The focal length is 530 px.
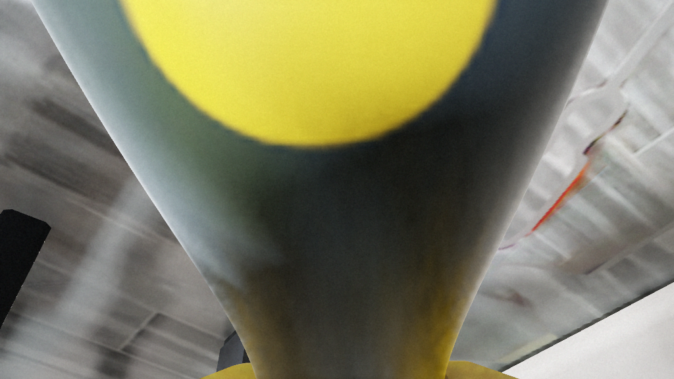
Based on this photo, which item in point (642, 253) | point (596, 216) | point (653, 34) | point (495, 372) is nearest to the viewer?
point (495, 372)

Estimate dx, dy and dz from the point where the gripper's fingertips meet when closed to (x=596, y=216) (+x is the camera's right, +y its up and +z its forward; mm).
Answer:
(158, 17, 236)

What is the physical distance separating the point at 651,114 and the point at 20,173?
34.7 centimetres

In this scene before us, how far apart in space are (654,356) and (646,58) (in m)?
0.222

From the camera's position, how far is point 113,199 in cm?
31.5

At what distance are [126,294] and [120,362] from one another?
0.091 m

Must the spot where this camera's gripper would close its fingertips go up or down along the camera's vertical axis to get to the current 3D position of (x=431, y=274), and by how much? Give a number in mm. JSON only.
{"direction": "up", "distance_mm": 27}

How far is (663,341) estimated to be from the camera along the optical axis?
1.208 feet

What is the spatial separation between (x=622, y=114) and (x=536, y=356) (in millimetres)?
221

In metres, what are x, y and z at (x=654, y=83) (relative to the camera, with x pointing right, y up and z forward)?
(0.160, 0.054, 0.267)

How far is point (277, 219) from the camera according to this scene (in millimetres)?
33

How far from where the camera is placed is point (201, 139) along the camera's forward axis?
2.9 cm

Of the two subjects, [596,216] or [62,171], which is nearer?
[62,171]

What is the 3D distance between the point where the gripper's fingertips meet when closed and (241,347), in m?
0.300

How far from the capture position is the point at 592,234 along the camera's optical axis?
0.338 meters

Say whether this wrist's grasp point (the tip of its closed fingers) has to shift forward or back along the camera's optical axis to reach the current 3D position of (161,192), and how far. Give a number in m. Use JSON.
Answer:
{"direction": "back", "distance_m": 0.055}

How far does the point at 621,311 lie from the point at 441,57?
0.421 meters

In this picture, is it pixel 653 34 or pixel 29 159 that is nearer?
pixel 653 34

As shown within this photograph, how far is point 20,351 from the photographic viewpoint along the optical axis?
0.416 m

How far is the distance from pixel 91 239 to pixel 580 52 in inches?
13.85

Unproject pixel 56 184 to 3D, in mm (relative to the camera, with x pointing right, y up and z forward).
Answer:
(-162, 3, 307)

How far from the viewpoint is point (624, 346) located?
38.7cm

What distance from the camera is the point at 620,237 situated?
340 mm

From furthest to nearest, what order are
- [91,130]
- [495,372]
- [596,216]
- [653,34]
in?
[596,216], [91,130], [653,34], [495,372]

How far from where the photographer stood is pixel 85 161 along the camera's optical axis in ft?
0.971

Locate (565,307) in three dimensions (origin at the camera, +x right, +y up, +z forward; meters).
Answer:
(0.166, -0.086, 0.387)

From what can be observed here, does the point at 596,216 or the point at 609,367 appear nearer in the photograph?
the point at 596,216
